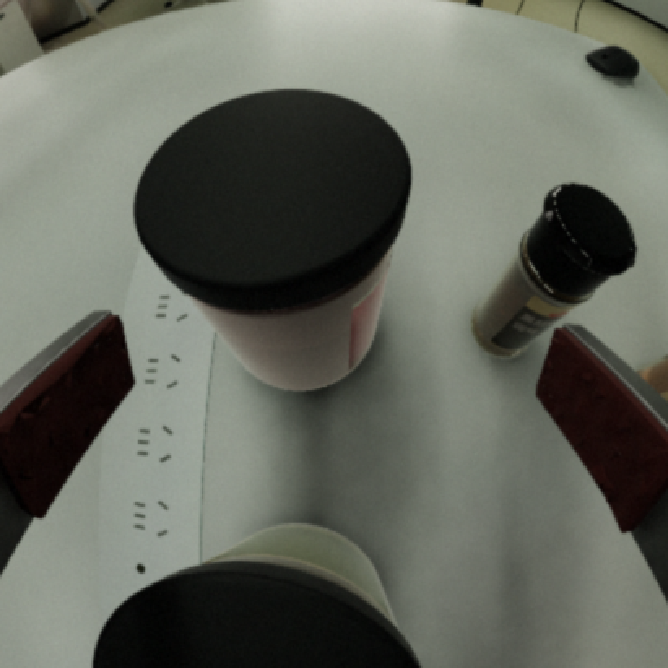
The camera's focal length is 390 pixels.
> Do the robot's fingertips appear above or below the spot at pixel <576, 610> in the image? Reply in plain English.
In the image, the robot's fingertips are above the spot at pixel <576, 610>.
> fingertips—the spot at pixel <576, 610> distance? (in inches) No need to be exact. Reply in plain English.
approx 9 inches
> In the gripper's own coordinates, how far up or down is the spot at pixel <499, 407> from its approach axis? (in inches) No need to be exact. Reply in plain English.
The gripper should go 3 inches down.
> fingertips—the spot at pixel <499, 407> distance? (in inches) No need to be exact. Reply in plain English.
approx 6 inches
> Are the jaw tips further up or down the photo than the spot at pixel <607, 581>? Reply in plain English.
In the photo, the jaw tips appear further up.
